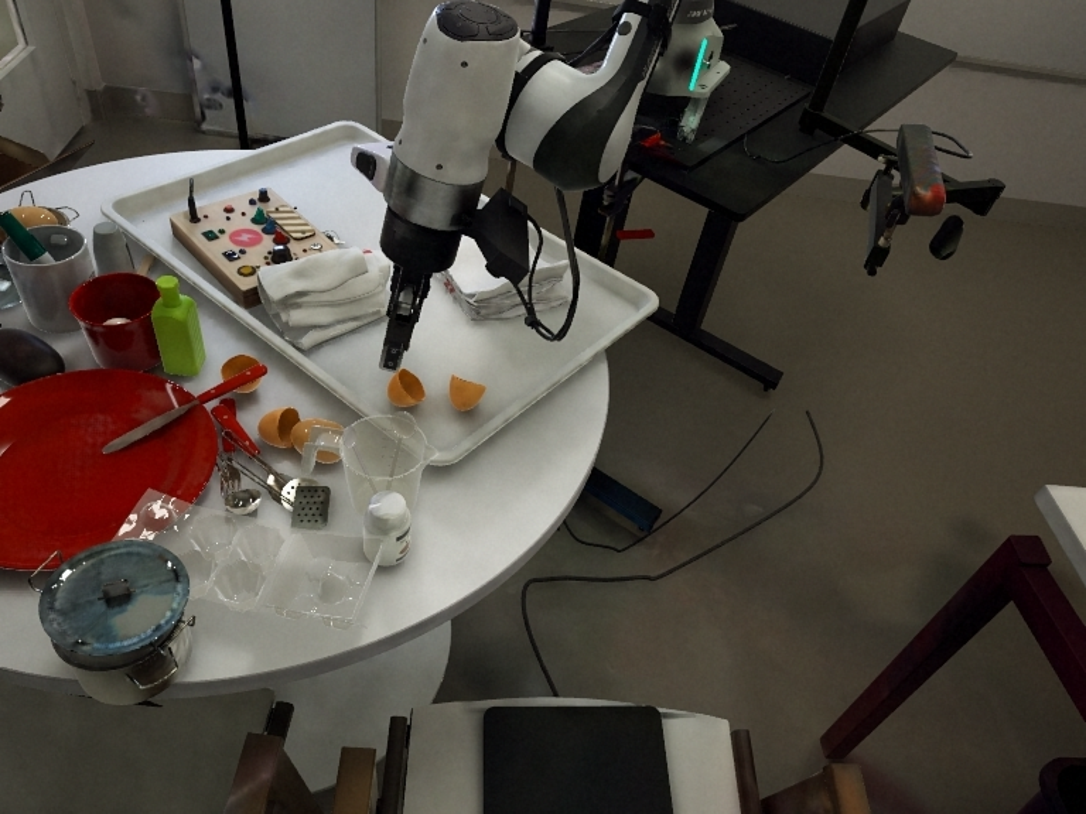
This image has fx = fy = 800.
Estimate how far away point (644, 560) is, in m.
1.733
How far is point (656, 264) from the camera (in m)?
2.556
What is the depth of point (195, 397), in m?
0.869
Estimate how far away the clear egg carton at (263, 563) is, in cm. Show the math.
Real size ≈ 23.0 cm
Endpoints: (116, 534), (368, 585)
Apparent size = √((368 - 116)² + (585 - 534)²) = 257 px
Depth = focal length · real size / apparent size = 800 · 23.0 / 257 = 71.6 cm
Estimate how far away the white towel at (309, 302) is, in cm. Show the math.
Real size ≈ 15.0 cm
Endpoints: (267, 313), (387, 283)
Apparent size = √((387 - 267)² + (313 - 283)²) = 124 px
Depth = focal length · real size / apparent size = 800 · 15.0 / 124 = 96.8 cm
